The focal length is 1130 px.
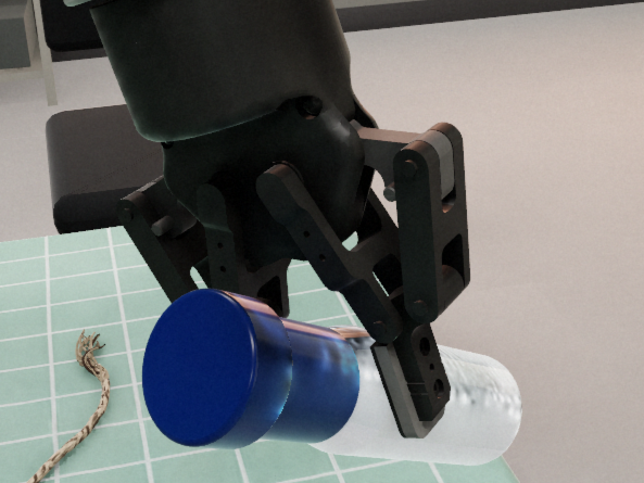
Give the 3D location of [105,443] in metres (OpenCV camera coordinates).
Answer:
(-0.118, 0.110, 0.622)

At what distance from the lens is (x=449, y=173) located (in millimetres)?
348

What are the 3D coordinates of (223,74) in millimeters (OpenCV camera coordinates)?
(-29, -50, 337)

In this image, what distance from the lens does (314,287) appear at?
778mm

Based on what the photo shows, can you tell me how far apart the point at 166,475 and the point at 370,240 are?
0.27m

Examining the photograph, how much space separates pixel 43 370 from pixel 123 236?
19.2 cm

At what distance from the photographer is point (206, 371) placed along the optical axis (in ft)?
1.12

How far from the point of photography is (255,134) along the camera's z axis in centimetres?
36.6

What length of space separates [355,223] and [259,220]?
0.03m

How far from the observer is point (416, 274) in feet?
1.16

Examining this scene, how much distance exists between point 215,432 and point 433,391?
8.4cm

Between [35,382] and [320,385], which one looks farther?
[35,382]

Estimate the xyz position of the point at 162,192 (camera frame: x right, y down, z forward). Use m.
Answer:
(-0.058, -0.018, 0.410)

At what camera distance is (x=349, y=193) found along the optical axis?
360mm

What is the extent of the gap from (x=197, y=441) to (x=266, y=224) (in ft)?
0.26

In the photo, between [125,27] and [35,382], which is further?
[35,382]

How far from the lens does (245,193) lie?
379mm

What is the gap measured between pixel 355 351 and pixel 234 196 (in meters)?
0.07

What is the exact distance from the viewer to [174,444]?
61.9 centimetres

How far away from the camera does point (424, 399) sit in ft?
1.25
